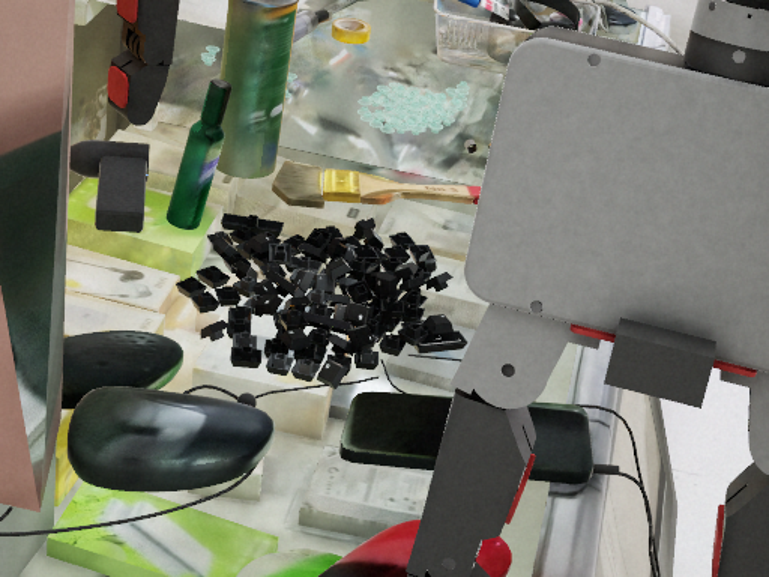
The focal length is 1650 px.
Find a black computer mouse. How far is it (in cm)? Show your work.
Location: (126, 421)
Endpoints: (67, 433), (267, 453)
Size in the image = sqrt((267 - 67)**2 + (453 - 433)**2) = 201 px
Physical size ~ 13.0 cm
Depth = focal length * physical size / size in the image = 1650 * 13.0 / 201 = 106.7 cm
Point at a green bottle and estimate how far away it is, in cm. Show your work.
Location: (211, 138)
Endpoints: (182, 156), (216, 165)
Size in the image = sqrt((216 - 182)**2 + (165 - 156)**2) = 35 px
Physical size ~ 2.9 cm
Depth = focal length * physical size / size in the image = 1650 * 2.9 / 35 = 136.7 cm
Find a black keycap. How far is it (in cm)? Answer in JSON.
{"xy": [293, 338], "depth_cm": 120.6}
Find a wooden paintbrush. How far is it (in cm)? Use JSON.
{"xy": [377, 190], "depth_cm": 145.9}
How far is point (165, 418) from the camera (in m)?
1.081
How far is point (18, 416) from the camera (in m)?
1.000
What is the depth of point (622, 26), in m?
1.884
